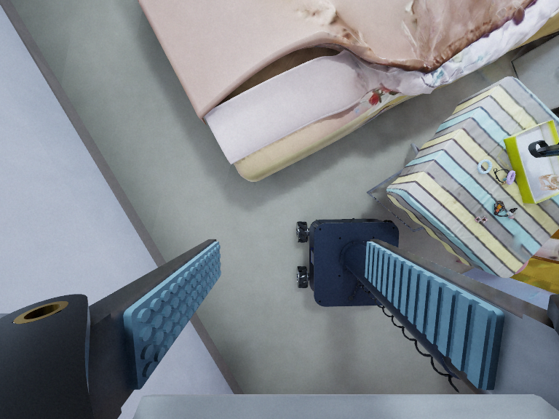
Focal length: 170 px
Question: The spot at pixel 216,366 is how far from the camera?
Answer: 121.7 cm

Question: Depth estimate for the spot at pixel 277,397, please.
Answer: 2.2 cm

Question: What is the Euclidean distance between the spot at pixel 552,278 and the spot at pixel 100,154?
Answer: 292.7 cm

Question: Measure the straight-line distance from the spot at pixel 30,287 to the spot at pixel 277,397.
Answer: 111.4 cm

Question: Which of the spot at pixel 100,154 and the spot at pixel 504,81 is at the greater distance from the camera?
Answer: The spot at pixel 100,154

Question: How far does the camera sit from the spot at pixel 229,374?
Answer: 127.9 cm

